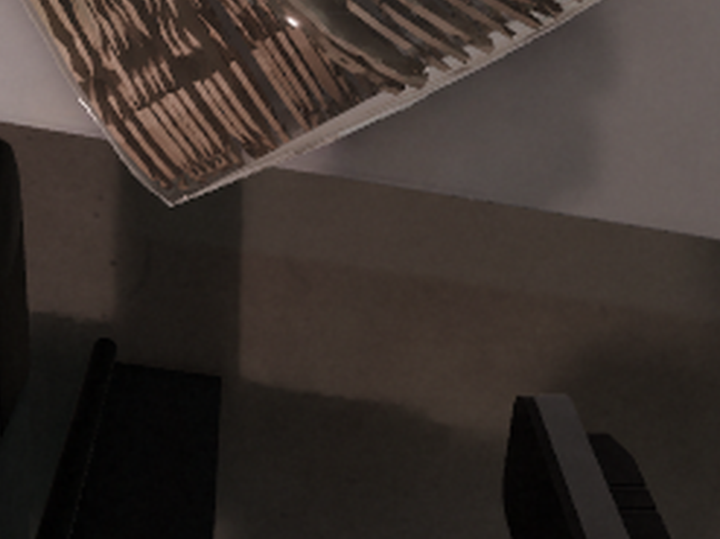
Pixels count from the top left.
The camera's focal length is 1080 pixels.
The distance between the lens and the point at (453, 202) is 46.5 inches.
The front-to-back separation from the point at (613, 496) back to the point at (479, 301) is 42.8 inches.
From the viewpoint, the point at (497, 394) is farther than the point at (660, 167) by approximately 35.6 inches.
